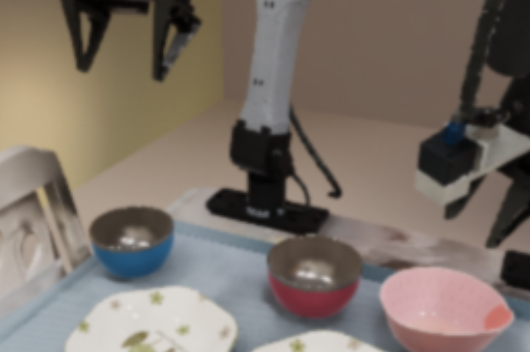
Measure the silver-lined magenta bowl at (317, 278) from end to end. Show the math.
Real span ≈ 12.1 cm
Edges: (267, 277), (359, 277)
Apparent span = 359 − 267 = 92 px
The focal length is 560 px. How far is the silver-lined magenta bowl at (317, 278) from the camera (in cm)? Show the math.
Depth = focal length × real span / apparent span = 560 × 12.1 / 92 = 73.7 cm
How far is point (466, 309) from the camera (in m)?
0.674
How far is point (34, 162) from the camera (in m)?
0.808
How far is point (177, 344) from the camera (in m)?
0.670
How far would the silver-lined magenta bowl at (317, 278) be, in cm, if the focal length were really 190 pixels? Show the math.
Depth = focal length × real span / apparent span = 190 × 12.1 / 92 = 25.0 cm
